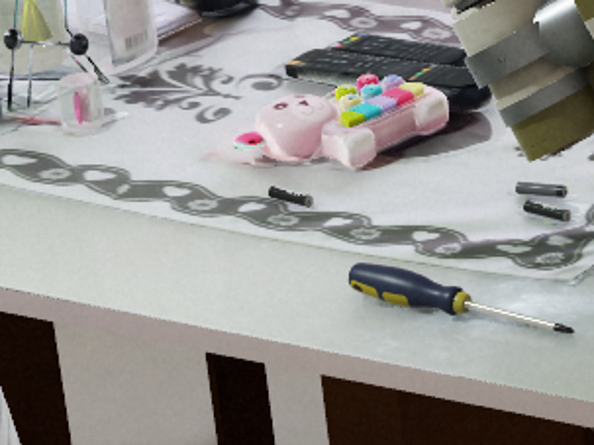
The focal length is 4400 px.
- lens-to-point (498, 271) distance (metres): 3.48
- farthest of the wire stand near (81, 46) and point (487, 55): wire stand near (81, 46)
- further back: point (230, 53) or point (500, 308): point (230, 53)
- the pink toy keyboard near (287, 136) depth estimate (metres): 3.72
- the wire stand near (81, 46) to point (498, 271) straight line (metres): 0.57
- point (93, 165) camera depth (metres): 3.78
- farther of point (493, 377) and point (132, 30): point (132, 30)
